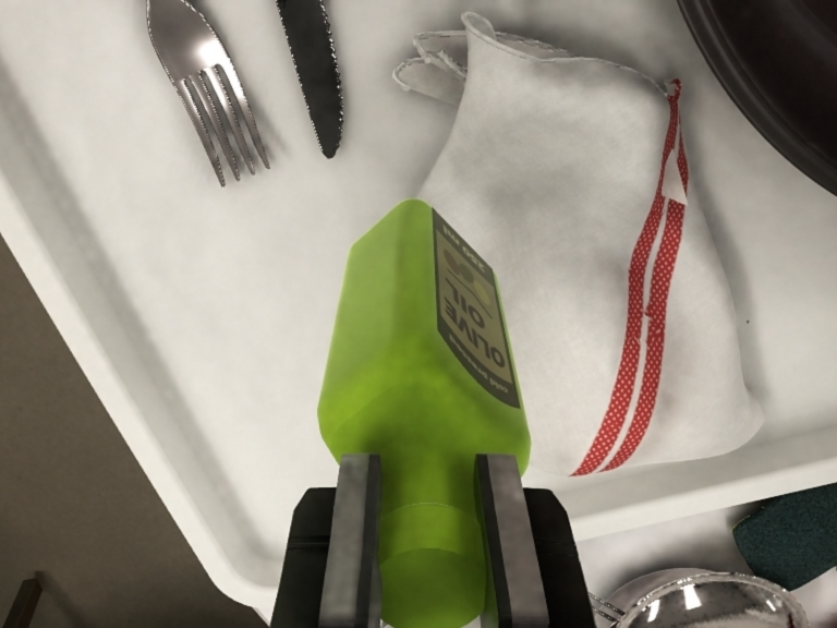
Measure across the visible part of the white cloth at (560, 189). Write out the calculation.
Real size ≈ 15.8 cm
Opposite edges: (522, 37), (630, 466)
Size in pixels = sqrt((630 - 522)^2 + (466 - 37)^2) = 442 px
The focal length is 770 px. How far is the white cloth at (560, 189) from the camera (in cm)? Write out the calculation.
Depth = focal length * real size / size in pixels = 770 * 15.8 / 442 = 27.5 cm
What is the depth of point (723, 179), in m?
0.300
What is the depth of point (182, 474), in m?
0.344
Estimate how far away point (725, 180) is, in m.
0.300
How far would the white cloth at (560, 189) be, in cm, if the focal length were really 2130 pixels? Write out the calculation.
Depth = focal length * real size / size in pixels = 2130 * 15.8 / 442 = 76.1 cm
